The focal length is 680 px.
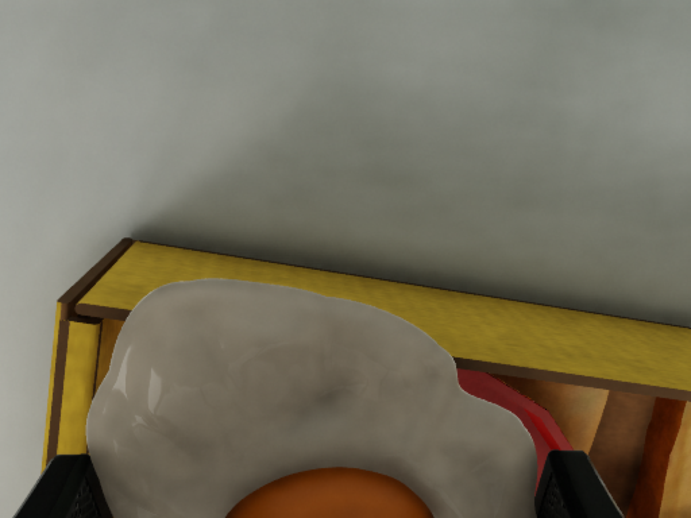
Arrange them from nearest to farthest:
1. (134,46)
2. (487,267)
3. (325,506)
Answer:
(325,506)
(134,46)
(487,267)

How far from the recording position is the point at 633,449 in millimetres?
221

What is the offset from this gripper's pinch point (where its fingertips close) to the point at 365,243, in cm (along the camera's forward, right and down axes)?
(8.1, 1.0, -4.3)

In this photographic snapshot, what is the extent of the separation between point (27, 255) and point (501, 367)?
0.132 m

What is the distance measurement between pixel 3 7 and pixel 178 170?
0.059 meters

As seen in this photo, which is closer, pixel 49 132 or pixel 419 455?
pixel 419 455

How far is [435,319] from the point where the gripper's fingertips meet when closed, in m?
0.063

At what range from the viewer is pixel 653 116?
7.74 inches

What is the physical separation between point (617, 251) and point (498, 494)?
4.62 inches

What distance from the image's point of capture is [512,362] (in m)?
0.149

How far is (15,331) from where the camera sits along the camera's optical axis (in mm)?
196

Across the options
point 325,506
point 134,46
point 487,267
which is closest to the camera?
point 325,506

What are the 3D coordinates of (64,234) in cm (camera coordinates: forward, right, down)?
(19.0, -7.8, -0.7)

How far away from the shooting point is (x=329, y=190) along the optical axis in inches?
7.62

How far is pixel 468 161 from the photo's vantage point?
0.195 metres

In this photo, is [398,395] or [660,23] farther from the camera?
[660,23]

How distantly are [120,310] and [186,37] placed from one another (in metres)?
0.082

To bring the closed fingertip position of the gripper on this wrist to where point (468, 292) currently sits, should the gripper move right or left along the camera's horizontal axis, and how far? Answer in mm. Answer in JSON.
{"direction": "right", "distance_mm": 41}

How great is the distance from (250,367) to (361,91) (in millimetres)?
107

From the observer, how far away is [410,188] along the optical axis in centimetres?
19.6

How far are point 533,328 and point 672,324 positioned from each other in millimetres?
64

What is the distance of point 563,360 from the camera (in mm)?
157

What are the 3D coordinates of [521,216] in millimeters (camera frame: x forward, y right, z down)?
(201, 52, -12)

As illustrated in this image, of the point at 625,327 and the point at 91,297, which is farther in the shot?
the point at 625,327

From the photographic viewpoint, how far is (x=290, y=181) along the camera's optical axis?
0.630 feet

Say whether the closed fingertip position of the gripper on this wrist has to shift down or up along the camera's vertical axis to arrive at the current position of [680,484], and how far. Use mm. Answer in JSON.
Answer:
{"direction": "down", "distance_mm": 31}

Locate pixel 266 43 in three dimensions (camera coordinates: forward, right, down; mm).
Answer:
(182, -21, -57)
